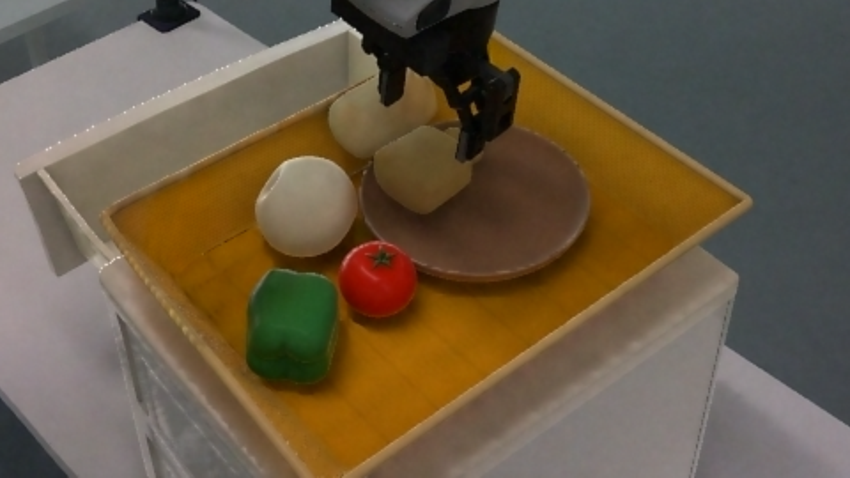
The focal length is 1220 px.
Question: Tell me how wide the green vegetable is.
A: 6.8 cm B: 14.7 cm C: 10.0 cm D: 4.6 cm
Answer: A

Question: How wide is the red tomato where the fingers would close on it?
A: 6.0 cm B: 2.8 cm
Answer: A

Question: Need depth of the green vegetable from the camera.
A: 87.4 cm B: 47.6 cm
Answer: A

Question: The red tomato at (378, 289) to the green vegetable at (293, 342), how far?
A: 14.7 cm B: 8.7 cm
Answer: B

